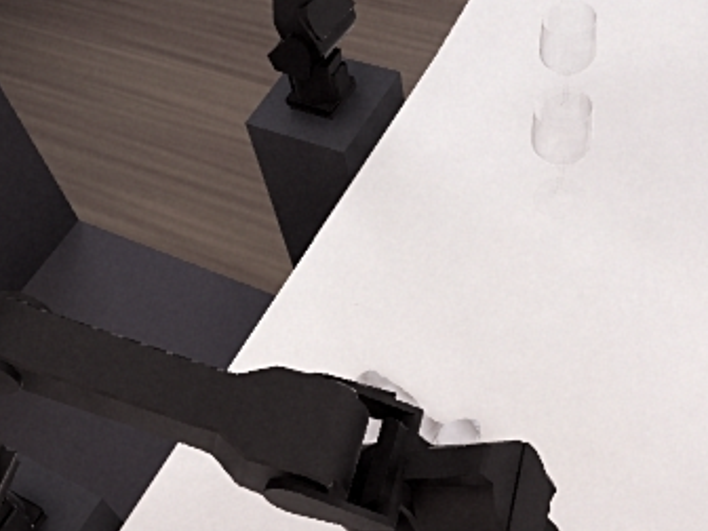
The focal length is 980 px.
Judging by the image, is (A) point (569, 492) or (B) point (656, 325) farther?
(B) point (656, 325)

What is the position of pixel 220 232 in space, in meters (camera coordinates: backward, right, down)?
(-2.067, -0.284, -0.068)

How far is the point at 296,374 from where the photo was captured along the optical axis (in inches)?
21.76

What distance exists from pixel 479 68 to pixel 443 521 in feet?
2.492

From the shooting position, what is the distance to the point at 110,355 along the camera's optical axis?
0.543 meters

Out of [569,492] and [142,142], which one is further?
[142,142]

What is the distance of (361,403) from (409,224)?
1.724 ft

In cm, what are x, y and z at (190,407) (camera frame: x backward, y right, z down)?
(-53.7, -9.1, 7.9)

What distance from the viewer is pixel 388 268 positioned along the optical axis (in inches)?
40.66

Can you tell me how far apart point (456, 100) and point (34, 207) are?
2.143ft

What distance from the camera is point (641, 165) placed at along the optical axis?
106.5cm

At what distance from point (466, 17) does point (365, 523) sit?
853 millimetres

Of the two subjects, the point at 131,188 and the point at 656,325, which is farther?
the point at 131,188

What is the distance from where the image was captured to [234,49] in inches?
95.17

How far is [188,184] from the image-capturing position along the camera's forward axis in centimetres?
216.8

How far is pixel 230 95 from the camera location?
2319 millimetres

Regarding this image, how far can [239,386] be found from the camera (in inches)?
21.52

